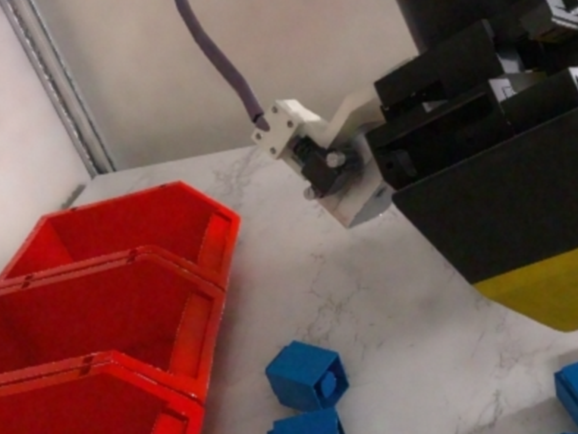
Need the farther of point [44, 24] and point [50, 405] from the camera. Tell me briefly.
Point [44, 24] is further away.
In this picture, how far from the camera is the red container near [200, 229]? Roughly is fine. Tell me briefly.
I'd estimate 0.63 m.
Please report the distance between the lens and point [52, 412]. Roughly is fine. Tell me briefly.
Roughly 0.42 m from the viewpoint.
